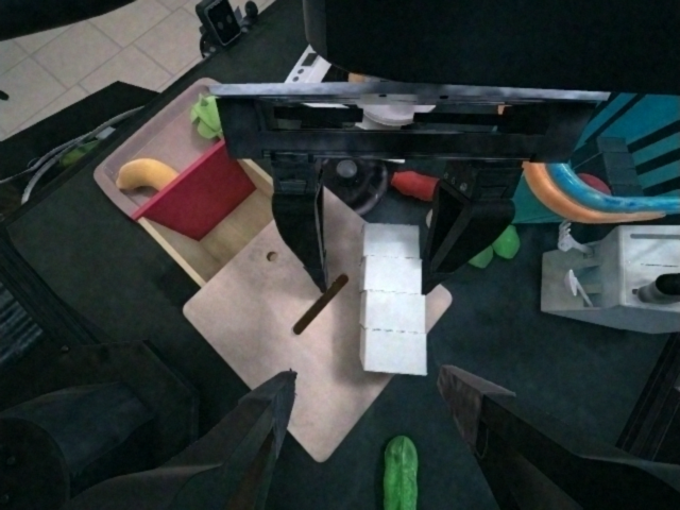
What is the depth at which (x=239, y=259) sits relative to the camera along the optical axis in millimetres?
178

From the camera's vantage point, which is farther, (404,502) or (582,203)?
(404,502)

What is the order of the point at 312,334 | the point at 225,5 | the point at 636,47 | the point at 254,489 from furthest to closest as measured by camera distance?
the point at 225,5 → the point at 312,334 → the point at 254,489 → the point at 636,47

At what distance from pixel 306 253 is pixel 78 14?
0.104 meters

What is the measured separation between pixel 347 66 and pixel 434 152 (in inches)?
3.71

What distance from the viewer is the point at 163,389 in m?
0.234

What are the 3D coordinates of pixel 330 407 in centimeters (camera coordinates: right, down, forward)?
(-0.6, 10.5, 15.5)

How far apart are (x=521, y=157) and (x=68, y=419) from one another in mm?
353

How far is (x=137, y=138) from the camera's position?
0.316 m

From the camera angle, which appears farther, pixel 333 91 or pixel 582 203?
pixel 582 203

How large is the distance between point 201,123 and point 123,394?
0.323 meters

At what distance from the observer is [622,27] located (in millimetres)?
14

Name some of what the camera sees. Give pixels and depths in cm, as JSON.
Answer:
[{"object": "green toy pea pod", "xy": [396, 478], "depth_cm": 21.7}, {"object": "toy knife", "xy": [668, 288], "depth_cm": 13.4}, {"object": "yellow banana", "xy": [136, 172], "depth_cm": 27.8}, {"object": "white block", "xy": [372, 236], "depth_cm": 14.3}]

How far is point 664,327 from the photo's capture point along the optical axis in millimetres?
212

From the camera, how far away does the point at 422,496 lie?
23.5 centimetres

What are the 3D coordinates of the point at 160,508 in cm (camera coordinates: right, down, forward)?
(-2.9, 4.1, 3.6)

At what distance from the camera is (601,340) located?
0.880 ft

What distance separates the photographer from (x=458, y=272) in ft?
0.937
